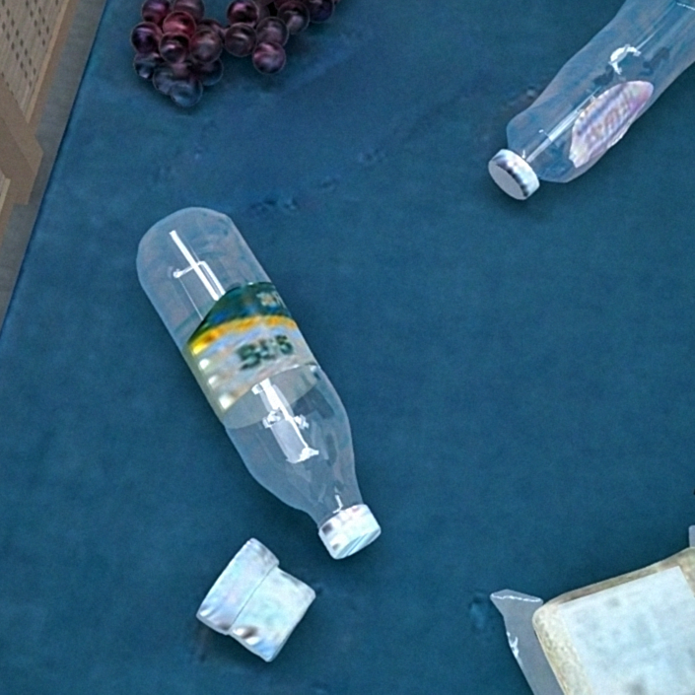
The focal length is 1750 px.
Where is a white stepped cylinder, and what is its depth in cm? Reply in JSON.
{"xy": [259, 616], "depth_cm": 96.7}
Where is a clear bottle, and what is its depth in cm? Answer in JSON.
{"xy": [647, 58], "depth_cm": 104.9}
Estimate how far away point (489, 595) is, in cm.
100.3
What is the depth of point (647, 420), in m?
1.026
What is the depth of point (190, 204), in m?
1.114
